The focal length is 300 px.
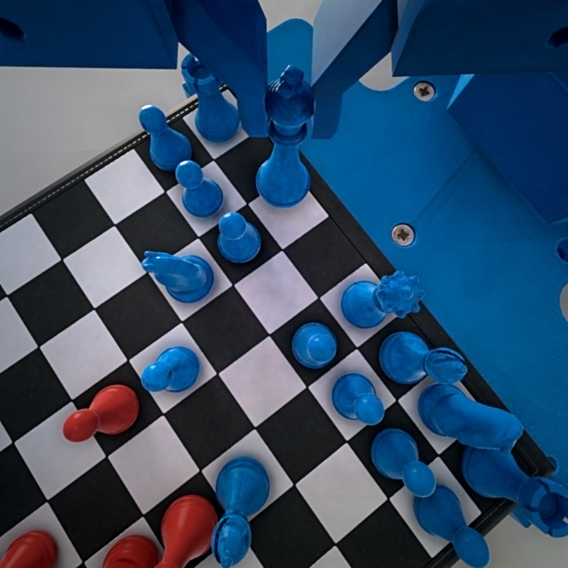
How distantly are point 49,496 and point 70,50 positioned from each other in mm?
124

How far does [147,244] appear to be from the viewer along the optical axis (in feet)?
0.35

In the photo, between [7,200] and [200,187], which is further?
[7,200]

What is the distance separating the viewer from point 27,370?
0.329 ft

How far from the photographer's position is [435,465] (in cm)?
9.8

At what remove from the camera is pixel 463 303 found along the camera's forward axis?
11.3 cm

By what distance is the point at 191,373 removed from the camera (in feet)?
0.31

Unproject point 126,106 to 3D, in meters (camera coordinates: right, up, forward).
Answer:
(-0.071, 0.080, 0.134)

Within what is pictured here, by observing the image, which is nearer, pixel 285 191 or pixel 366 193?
pixel 285 191

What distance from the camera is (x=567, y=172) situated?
4.03 inches

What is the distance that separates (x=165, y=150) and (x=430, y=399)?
122 mm

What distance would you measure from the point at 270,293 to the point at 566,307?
0.12 meters

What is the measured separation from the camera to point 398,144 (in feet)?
0.40

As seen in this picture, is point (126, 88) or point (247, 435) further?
point (126, 88)

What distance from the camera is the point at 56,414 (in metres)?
0.10

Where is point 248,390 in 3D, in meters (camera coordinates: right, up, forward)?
(-0.012, -0.036, 0.101)

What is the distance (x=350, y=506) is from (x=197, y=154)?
13.3cm
